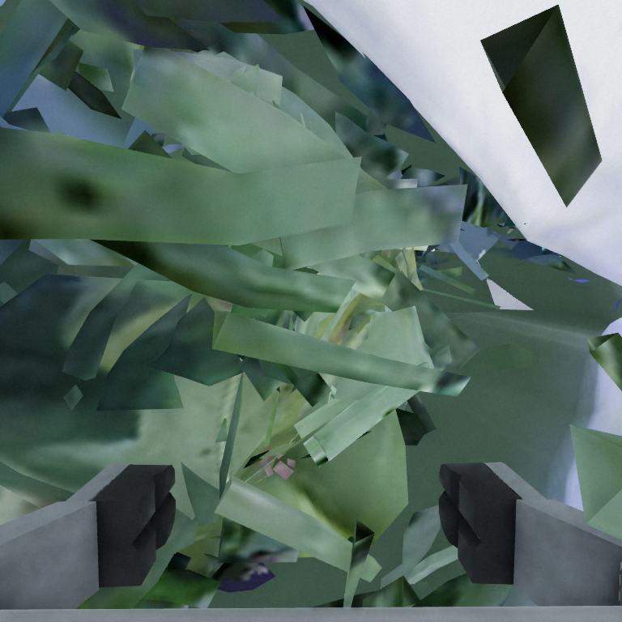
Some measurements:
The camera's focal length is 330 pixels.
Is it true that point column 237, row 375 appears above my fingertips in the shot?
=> Yes.
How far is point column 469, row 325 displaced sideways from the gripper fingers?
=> Taken left-right from the claw, point column 469, row 325 is located 11.6 cm to the right.
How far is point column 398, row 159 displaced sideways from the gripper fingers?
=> Taken left-right from the claw, point column 398, row 159 is located 3.0 cm to the right.
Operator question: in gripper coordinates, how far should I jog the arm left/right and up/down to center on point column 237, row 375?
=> The sideways and vertical offset from the gripper's axis to point column 237, row 375 is 2.0 cm to the left and 2.6 cm up.
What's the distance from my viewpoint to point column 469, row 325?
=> Point column 469, row 325 has a depth from the camera of 23.7 cm.
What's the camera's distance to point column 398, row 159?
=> Seen from the camera, point column 398, row 159 lies at a depth of 10.9 cm.
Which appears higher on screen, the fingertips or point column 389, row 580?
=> The fingertips are higher in the shot.
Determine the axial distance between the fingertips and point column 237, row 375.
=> The approach depth from the fingertips to point column 237, row 375 is about 1.2 cm.
